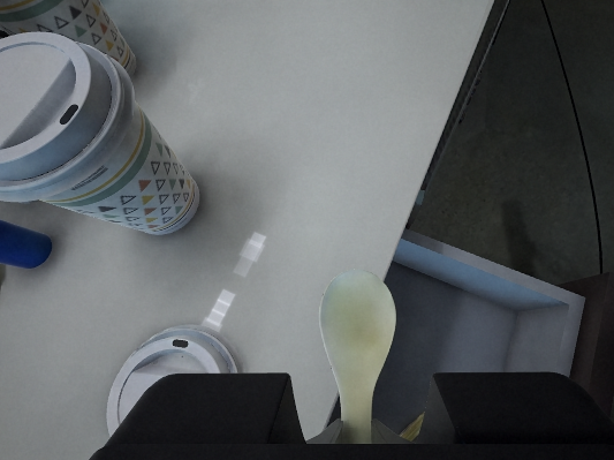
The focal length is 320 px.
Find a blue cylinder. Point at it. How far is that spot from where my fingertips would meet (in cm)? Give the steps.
Where the fingertips would meet: pixel (355, 427), depth: about 14.0 cm
Blue cylinder: pixel (27, 250), depth: about 24.1 cm
Forward = object depth - fingertip depth = 24.1 - 14.0 = 10.1 cm
Right of the fingertips: about -24.1 cm
Down from the fingertips: about -7.0 cm
Total distance = sqrt(forward^2 + right^2 + down^2) = sqrt(10.1^2 + (-24.1)^2 + (-7.0)^2) = 27.1 cm
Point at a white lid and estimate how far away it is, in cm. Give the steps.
Pixel: (63, 89)
Edges: (54, 33), (54, 194)
Size in pixels = 194 - 33 = 161 px
Actual size: about 8.1 cm
Depth = focal length * actual size / size in pixels = 320 * 8.1 / 161 = 16.1 cm
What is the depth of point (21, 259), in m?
0.241
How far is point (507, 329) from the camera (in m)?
0.386
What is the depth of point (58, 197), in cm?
16.5
